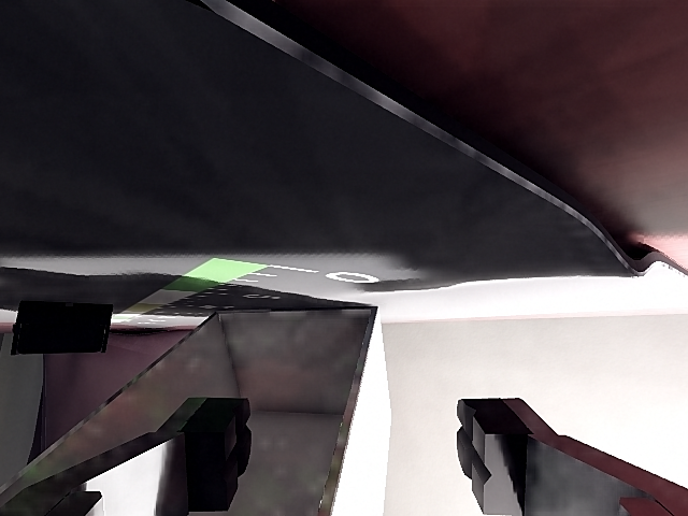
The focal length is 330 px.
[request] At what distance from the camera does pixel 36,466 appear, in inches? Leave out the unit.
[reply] 3.4
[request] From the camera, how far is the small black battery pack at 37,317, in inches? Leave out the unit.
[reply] 4.9
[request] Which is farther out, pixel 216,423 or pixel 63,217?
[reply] pixel 216,423
